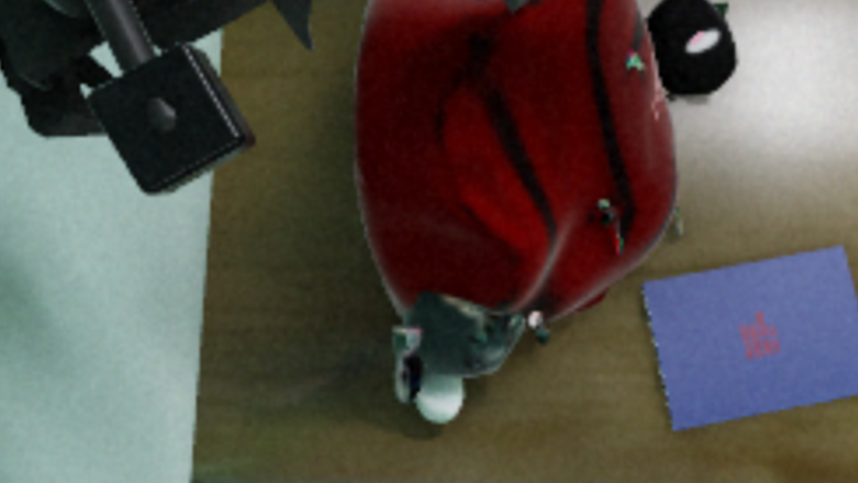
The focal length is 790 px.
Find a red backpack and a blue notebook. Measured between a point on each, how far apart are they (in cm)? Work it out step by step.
Red backpack: at (460, 152), depth ≈ 56.0 cm
Blue notebook: at (810, 299), depth ≈ 79.7 cm
Difference across the image ≈ 36.3 cm
Depth difference = 79.7 - 56.0 = 23.7 cm
Total distance = sqrt(difference across the image^2 + depth difference^2) = sqrt(36.3^2 + 23.7^2) = 43.4 cm
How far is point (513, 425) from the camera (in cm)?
78.1
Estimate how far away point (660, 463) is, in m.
0.775
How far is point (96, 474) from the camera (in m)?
0.601
